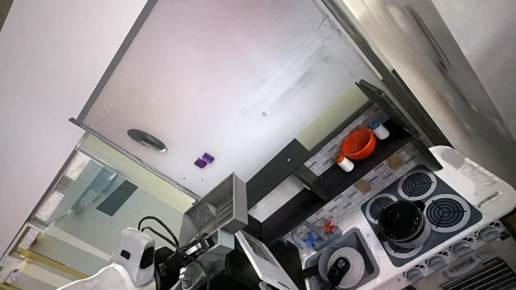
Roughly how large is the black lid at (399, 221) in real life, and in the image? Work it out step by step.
Real size ~ 11.0 cm
Edge pixels: (399, 201), (399, 239)
Apparent size = 239 - 201 = 38 px
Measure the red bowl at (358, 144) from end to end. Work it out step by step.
Real size ~ 10.3 cm
Edge pixels: (342, 143), (375, 143)
Apparent size = 375 - 342 = 33 px
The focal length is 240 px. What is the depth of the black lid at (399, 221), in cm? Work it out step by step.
Depth = focal length * real size / apparent size = 240 * 11.0 / 38 = 69.5 cm
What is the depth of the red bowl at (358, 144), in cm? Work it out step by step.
Depth = focal length * real size / apparent size = 240 * 10.3 / 33 = 74.9 cm
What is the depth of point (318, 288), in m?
0.850
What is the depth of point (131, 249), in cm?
38.2
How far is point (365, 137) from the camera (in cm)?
76.4
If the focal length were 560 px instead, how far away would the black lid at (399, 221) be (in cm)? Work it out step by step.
Depth = focal length * real size / apparent size = 560 * 11.0 / 38 = 162.1 cm
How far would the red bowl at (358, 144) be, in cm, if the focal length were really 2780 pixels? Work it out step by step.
Depth = focal length * real size / apparent size = 2780 * 10.3 / 33 = 867.7 cm
